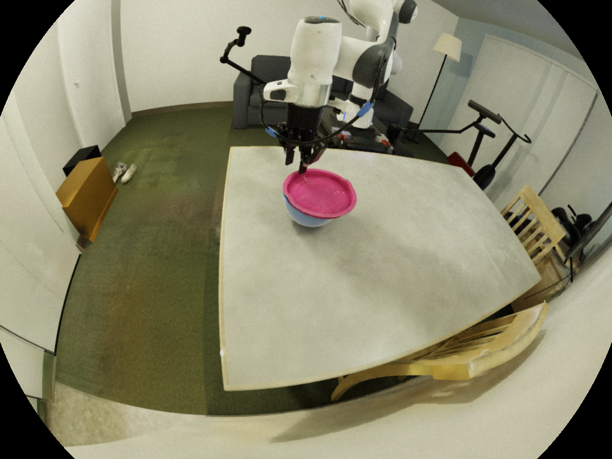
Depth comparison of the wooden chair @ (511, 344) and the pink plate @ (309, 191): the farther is the pink plate.
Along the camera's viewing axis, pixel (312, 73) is 33.0 cm out.
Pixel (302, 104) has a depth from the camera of 38.8 cm.
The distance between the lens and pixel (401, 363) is 41.5 cm.
